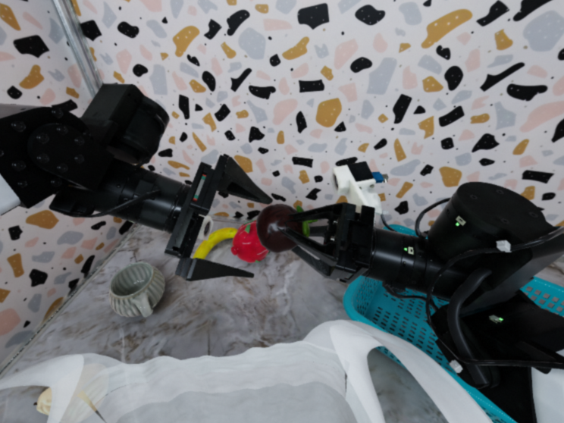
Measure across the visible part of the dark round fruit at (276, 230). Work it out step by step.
Actual size ~ 5.8 cm
Opposite edges: (273, 252), (282, 203)
Size in the image = sqrt((282 - 273)**2 + (252 - 203)**2) = 50 px
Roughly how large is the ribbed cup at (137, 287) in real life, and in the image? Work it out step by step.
Actual size ~ 10.6 cm
Opposite edges: (137, 262), (137, 315)
Size in the image = 315 - 262 = 53 px
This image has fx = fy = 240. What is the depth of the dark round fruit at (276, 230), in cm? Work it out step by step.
Distance from the camera = focal length * actual size / size in the image = 240 * 5.8 / 50 = 27.8 cm
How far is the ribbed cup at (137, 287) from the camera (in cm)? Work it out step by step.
Distance from the camera = focal length * actual size / size in the image = 240 * 10.6 / 53 = 48.0 cm
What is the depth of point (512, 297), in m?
0.22
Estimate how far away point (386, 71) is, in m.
0.48
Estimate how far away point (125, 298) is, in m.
0.46
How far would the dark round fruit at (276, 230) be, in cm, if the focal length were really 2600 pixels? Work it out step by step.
Distance from the camera = focal length * actual size / size in the image = 2600 * 5.8 / 50 = 301.6 cm
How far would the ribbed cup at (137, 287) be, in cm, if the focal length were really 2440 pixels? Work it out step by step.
Distance from the camera = focal length * actual size / size in the image = 2440 * 10.6 / 53 = 488.0 cm
